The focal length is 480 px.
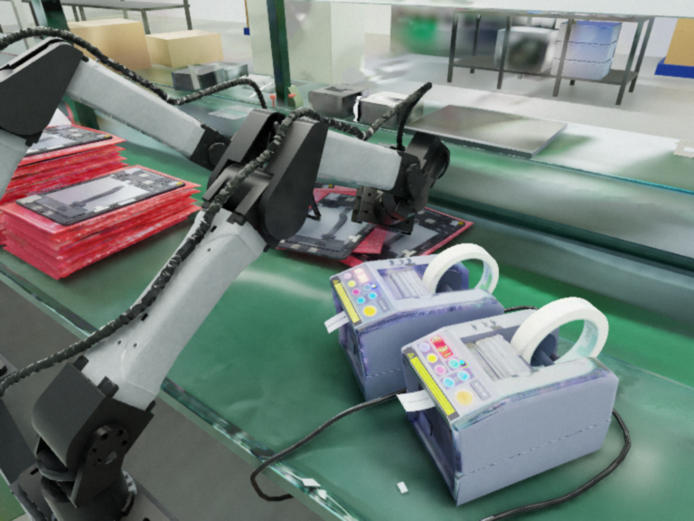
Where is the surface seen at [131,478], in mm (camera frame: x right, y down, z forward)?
(-218, 220, 487)

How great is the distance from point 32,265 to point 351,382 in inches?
25.18

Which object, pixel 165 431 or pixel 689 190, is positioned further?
pixel 165 431

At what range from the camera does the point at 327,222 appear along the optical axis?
0.945 m

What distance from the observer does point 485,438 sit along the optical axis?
432 mm

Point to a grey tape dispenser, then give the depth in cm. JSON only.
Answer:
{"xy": [500, 440], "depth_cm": 44.3}

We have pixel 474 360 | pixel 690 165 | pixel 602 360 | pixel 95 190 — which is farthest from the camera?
pixel 690 165

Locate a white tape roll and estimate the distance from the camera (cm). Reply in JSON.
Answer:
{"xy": [590, 337], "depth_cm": 51.1}

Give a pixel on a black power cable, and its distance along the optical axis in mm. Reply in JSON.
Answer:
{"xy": [271, 461], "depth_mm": 519}

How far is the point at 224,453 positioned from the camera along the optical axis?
1.382 meters

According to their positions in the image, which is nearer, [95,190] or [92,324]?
[92,324]

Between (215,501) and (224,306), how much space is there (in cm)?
76.2

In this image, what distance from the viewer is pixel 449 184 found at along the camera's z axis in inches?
45.21

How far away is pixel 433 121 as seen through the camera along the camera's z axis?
1.509 m

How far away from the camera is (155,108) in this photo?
662 mm

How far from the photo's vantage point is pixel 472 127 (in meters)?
1.449

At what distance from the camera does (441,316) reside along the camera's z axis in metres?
0.541

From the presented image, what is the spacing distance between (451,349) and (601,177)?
916 mm

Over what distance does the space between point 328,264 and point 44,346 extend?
57.00 inches

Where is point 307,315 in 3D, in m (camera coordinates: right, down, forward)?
(-0.061, 0.085, 0.743)
